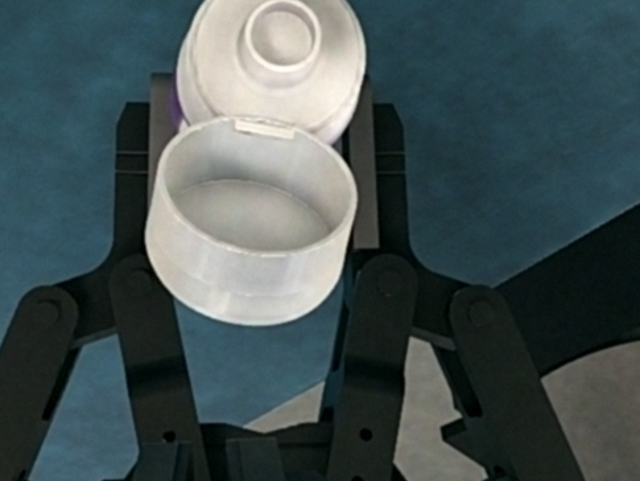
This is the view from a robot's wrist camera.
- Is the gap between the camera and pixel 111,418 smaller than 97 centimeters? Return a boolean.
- True
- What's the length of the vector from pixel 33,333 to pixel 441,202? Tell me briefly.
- About 27.0 centimeters, straight-line.
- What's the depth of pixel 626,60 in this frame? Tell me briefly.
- Roughly 41.5 centimeters from the viewpoint.
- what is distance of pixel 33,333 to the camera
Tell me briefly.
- Maybe 21.8 centimeters.
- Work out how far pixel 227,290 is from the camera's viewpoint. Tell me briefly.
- Roughly 16.8 centimeters.
